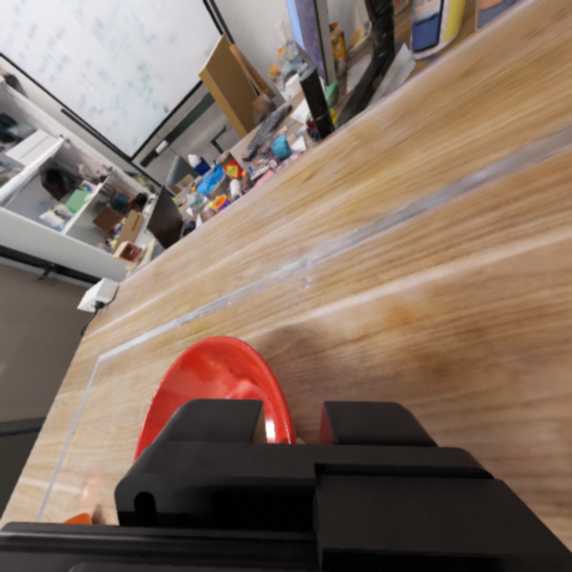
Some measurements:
more distant: the white power outlet box near <93, 297> or the laptop near <168, 221>: the laptop
the surface at <121, 310> z distance from camera: 54 cm
lens-to-blue container near <202, 185> distance: 74 cm
